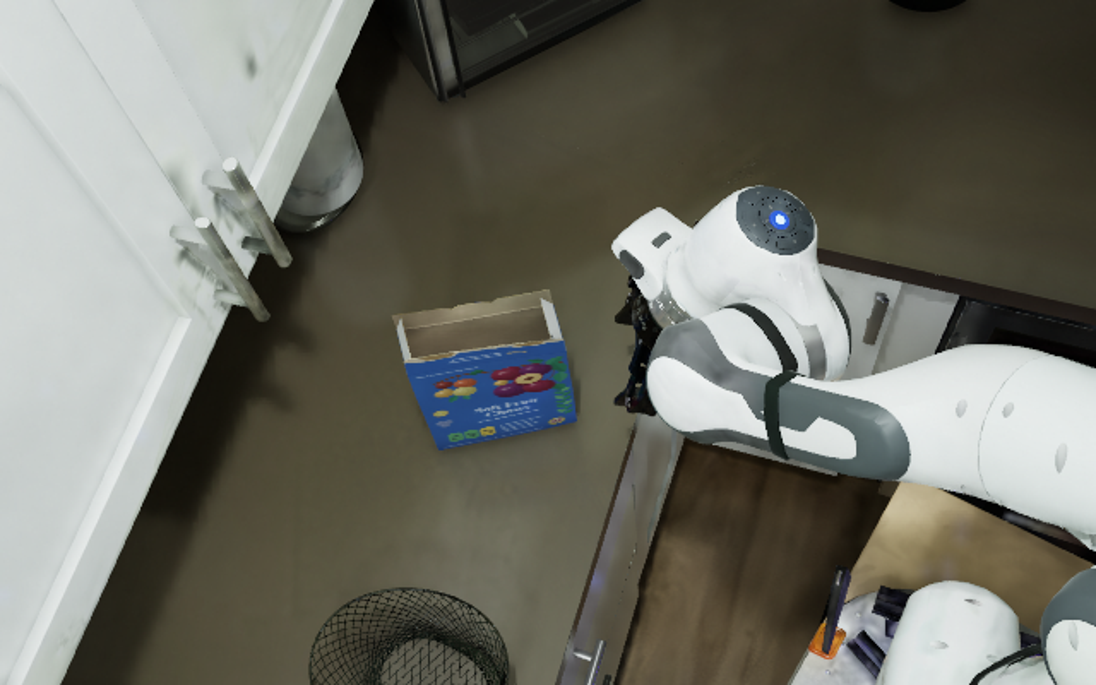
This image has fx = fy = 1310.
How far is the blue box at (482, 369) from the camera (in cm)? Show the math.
Physical size ≈ 16.6 cm
Opposite edges: (411, 384), (566, 353)
Size in the image = √((566 - 411)² + (384 - 353)²) = 158 px
Distance = focal length · physical size / size in the image = 1310 · 16.6 / 158 = 137.6 cm
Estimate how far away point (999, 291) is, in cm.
158.5
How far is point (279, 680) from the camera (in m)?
1.448
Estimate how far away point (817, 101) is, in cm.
171.3
